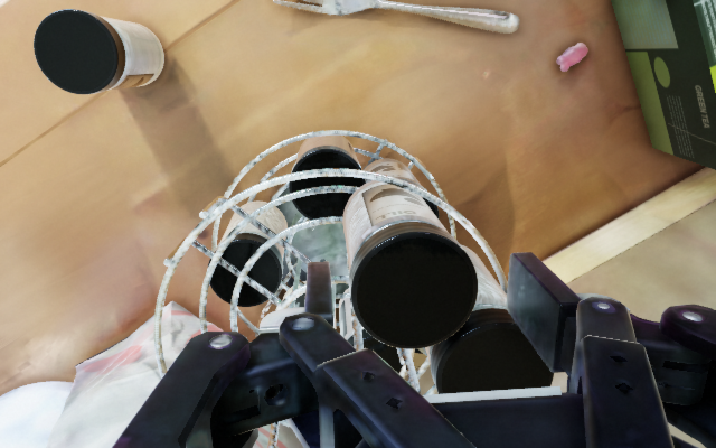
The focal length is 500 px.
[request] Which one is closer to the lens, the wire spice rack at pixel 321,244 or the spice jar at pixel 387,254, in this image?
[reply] the spice jar
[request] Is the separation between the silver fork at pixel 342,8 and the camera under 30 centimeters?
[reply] no
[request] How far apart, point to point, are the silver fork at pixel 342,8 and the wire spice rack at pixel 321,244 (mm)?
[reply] around 177 millimeters
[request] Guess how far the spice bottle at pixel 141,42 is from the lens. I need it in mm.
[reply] around 322 millimeters
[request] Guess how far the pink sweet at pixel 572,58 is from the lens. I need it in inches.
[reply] around 14.8 inches
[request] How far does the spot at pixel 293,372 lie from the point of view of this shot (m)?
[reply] around 0.115 meters
